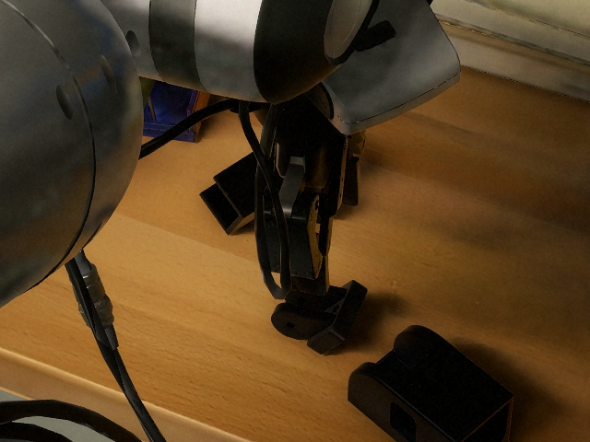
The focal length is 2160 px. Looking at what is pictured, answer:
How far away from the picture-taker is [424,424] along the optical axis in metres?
1.136

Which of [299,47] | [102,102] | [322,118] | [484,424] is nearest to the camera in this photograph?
[102,102]

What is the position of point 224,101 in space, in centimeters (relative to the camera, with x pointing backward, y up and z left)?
(-93.0, 5.1, 3.0)

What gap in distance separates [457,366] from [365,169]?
0.188 m

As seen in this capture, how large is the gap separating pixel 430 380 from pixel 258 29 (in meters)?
0.379

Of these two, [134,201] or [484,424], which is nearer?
[484,424]

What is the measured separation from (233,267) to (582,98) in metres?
0.247

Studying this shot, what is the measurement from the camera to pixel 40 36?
648 millimetres

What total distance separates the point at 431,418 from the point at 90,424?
1.703 ft

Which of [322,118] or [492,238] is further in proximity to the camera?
[492,238]

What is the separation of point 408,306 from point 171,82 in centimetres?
36.7

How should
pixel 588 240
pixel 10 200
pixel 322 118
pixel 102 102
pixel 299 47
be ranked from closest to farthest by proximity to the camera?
pixel 10 200 → pixel 102 102 → pixel 299 47 → pixel 322 118 → pixel 588 240

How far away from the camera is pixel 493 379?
3.758 ft

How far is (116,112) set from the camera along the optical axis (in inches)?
26.40

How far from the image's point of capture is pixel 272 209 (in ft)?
3.450

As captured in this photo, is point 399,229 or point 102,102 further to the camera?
point 399,229

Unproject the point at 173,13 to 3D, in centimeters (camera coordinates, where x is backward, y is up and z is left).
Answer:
(-86.6, 8.3, 4.9)

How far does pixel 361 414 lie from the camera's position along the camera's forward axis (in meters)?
1.188

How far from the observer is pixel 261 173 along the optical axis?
0.990m

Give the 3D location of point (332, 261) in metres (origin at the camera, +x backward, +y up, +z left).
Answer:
(-1.255, -0.023, -0.022)

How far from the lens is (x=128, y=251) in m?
1.261

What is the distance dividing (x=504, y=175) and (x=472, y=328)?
116 millimetres

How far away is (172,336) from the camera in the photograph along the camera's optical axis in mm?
1223
